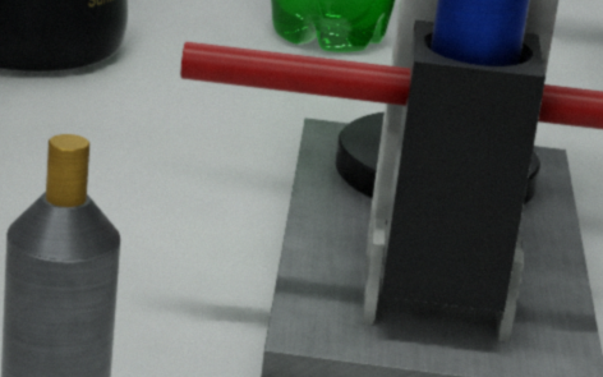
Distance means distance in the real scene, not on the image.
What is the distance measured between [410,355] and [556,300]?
73mm

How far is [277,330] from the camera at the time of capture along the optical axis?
1.932 feet

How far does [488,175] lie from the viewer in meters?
0.56

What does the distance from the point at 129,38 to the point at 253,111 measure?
0.10 metres

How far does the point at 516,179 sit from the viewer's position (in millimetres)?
564

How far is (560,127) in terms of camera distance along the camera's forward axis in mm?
825

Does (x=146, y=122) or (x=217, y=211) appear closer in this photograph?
(x=217, y=211)

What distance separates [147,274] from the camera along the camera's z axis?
0.65 meters

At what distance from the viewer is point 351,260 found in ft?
2.11

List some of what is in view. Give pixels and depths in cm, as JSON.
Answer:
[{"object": "grey machine", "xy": [399, 295], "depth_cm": 58.3}]

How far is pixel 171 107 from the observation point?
797mm

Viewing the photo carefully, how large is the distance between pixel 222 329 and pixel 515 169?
0.394 ft

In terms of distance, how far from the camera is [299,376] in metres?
0.58

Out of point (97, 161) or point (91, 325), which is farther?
point (97, 161)

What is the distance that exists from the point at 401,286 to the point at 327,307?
3.6 cm

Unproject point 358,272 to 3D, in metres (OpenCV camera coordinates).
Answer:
(0.020, 0.030, 0.634)

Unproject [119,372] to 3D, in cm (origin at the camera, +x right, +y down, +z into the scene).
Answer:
(-5.9, 5.9, 58.2)

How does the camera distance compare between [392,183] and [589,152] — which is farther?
[589,152]
